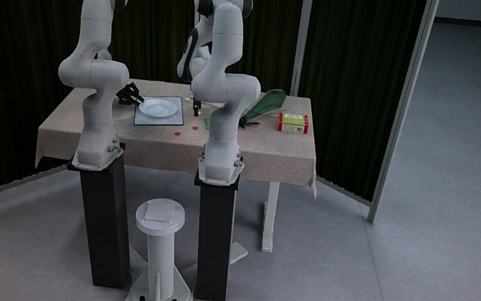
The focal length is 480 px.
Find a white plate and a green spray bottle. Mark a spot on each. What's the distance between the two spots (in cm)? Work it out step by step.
White plate: pixel (158, 110), depth ≈ 234.5 cm
Green spray bottle: pixel (269, 103), depth ≈ 237.0 cm
Difference in the image plane ≈ 54.1 cm
Depth difference = 237.0 - 234.5 = 2.5 cm
Distance = √(difference in the image plane² + depth difference²) = √(54.1² + 2.5²) = 54.2 cm
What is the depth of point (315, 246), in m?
2.679
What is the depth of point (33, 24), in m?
2.443
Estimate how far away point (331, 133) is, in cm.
285.8
